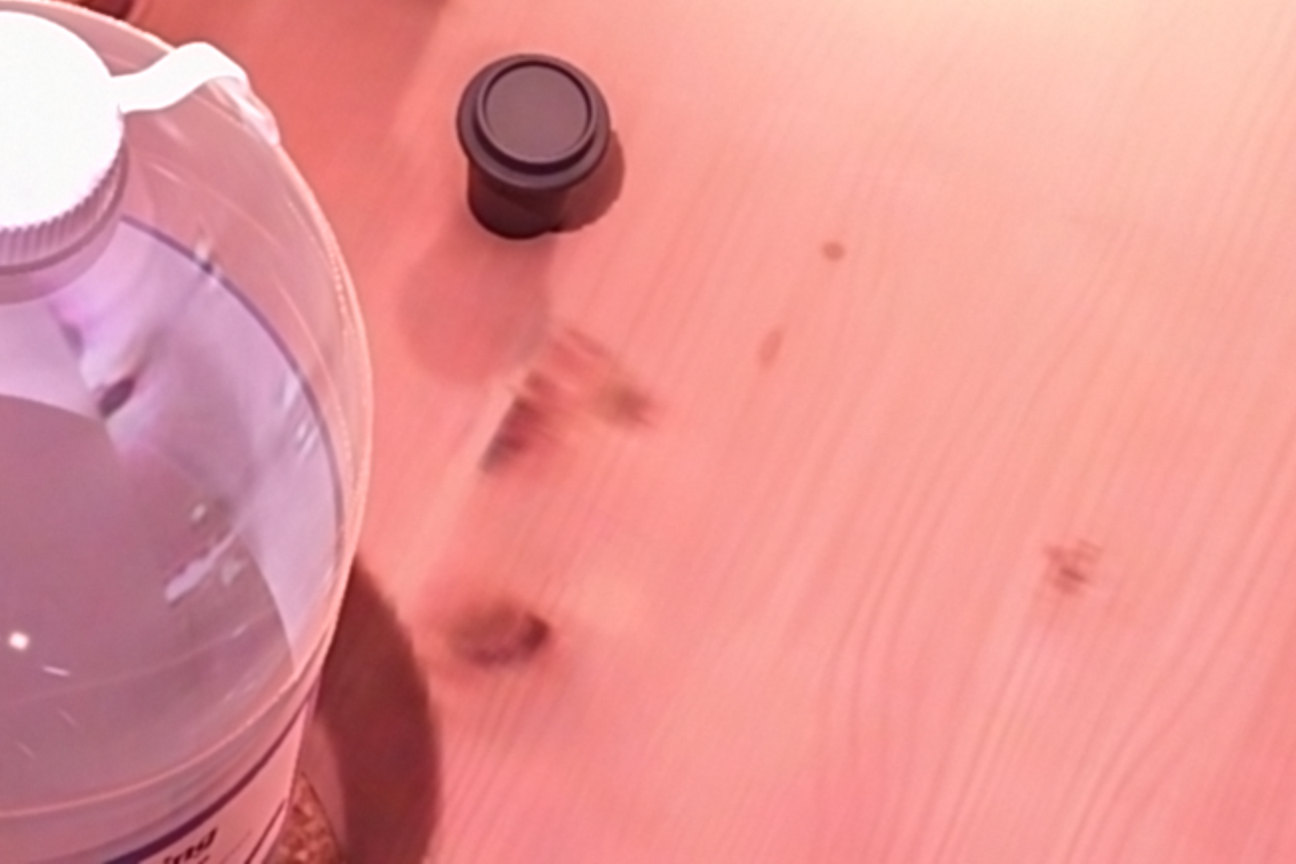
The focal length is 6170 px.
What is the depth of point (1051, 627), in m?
1.44
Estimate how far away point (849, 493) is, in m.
1.45
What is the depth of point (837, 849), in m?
1.40
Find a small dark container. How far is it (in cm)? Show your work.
Pixel: (564, 118)
Endpoints: (461, 97), (580, 183)
Size in the image = √((580 - 461)² + (183 - 97)²) = 147 px
Physical size ≈ 3.5 cm
Depth = focal length × physical size / size in the image = 6170 × 3.5 / 147 = 146.9 cm
